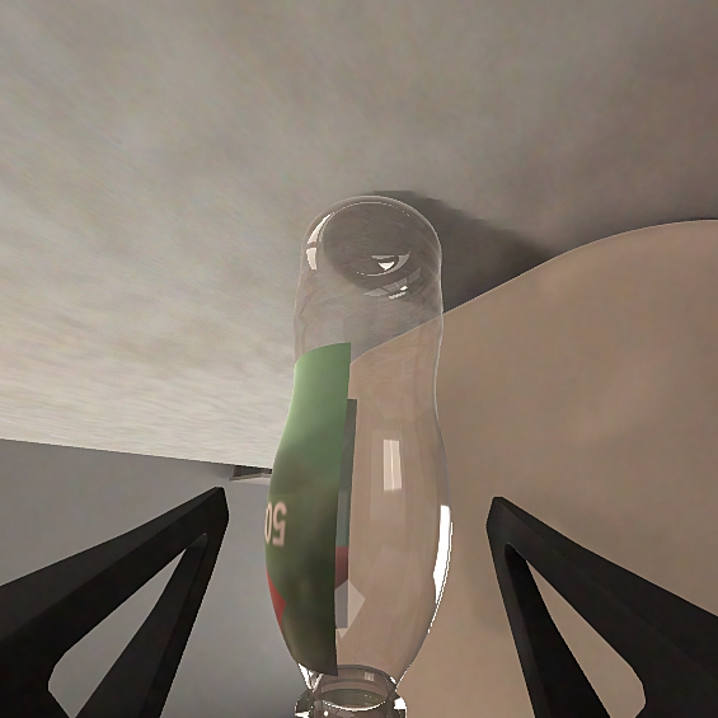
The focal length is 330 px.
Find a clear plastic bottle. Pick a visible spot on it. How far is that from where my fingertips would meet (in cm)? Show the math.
Where the fingertips would meet: pixel (358, 508), depth ≈ 11.3 cm
Clear plastic bottle: pixel (351, 595), depth ≈ 8.3 cm
Forward = object depth − fingertip depth = 8.3 − 11.3 = -3.0 cm
Right of the fingertips ≈ -0.1 cm
Down from the fingertips ≈ 1.4 cm
Straight-line distance = √(forward² + right² + down²) = √((-3.0)² + (-0.1)² + 1.4²) = 3.3 cm
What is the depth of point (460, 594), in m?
0.141
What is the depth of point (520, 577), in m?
0.096
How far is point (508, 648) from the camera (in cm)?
12.3
